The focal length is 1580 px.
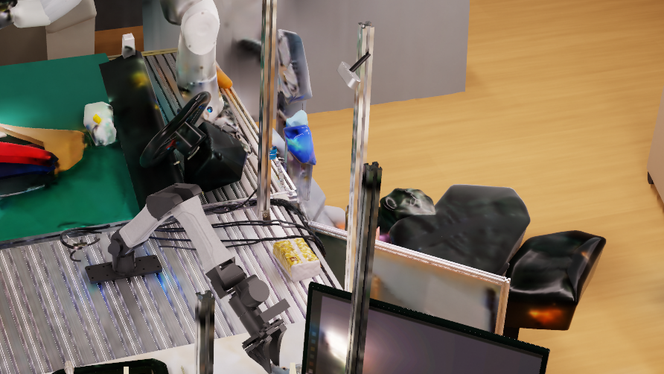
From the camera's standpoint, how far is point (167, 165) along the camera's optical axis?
468.1 cm

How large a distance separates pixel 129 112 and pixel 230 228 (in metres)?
0.718

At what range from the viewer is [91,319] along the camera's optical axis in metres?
4.075

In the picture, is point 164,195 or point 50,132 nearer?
point 164,195

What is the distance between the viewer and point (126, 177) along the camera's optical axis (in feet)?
15.365

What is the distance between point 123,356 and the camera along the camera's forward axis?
396.3cm

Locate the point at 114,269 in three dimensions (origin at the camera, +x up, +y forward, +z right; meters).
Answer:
(-0.220, 4.220, -0.582)

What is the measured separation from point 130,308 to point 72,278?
20.2 centimetres

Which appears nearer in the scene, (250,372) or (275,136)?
(250,372)

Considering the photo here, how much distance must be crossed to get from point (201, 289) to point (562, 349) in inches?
61.12

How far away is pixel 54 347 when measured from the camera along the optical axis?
3974mm

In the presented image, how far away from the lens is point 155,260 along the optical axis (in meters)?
4.280

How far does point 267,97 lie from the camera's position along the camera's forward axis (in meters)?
4.262

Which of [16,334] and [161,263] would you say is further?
[161,263]

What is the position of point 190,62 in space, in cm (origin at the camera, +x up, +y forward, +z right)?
(38.0, 480.8, -43.0)

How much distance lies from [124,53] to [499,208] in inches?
52.44

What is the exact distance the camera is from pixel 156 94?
16.696ft

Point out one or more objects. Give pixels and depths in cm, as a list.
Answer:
- steering wheel (208, 169): 460.2 cm
- white plastic bag (103, 108): 492.4 cm
- yellow tissue pack (288, 254): 426.0 cm
